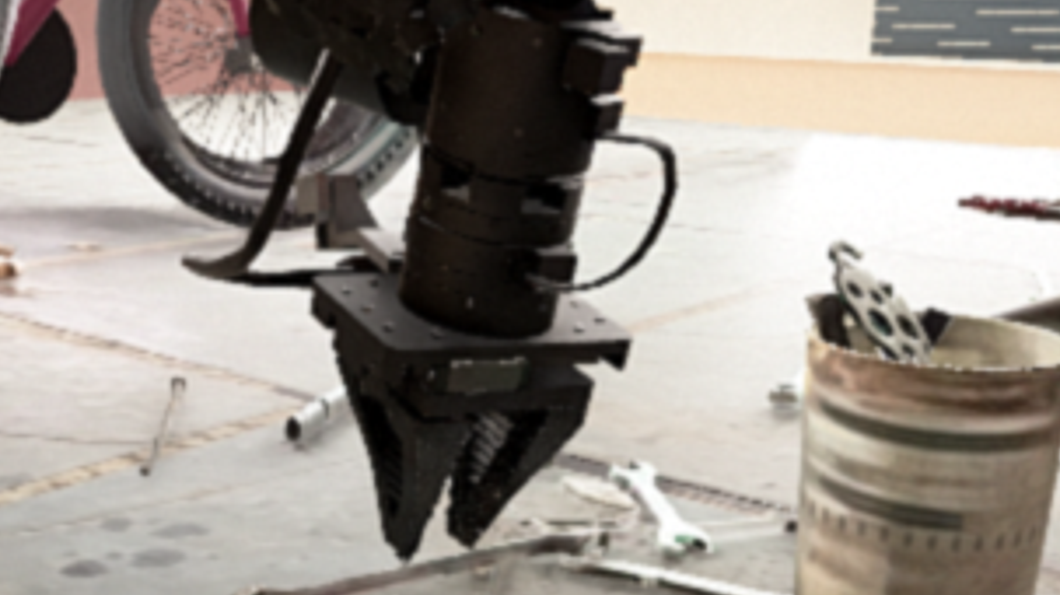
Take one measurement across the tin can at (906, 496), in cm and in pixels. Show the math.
Real size ≈ 11.2 cm
Opposite edges: (798, 491), (1052, 504)
Size in the image = √((1052 - 798)² + (504 - 491)²) = 254 px
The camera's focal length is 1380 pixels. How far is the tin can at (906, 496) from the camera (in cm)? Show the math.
Distance = focal length · real size / size in the image = 1380 · 11.2 / 254 = 60.9 cm
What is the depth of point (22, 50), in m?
1.94
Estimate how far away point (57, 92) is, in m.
1.94
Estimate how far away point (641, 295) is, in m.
1.49
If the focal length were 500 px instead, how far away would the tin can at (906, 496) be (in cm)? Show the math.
Distance = focal length · real size / size in the image = 500 · 11.2 / 254 = 22.0 cm
